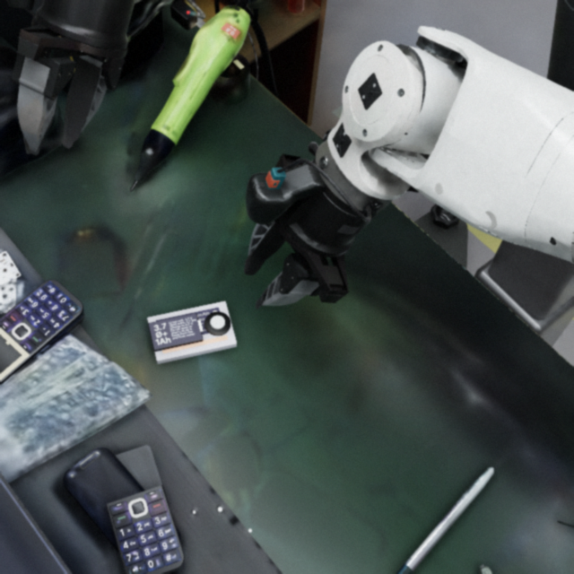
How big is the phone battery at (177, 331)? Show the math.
Physical size ≈ 5.3 cm
Opposite edges: (150, 337), (201, 326)
Size in pixels = √((201 − 150)² + (337 − 326)²) = 52 px
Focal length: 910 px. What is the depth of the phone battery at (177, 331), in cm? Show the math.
Depth = focal length × physical size / size in pixels = 910 × 5.3 / 52 = 92.8 cm
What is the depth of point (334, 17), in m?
2.29
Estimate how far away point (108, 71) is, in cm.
80.1
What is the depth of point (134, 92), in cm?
111.1
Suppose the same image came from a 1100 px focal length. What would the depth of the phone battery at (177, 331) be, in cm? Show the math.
Depth = focal length × physical size / size in pixels = 1100 × 5.3 / 52 = 112.1 cm
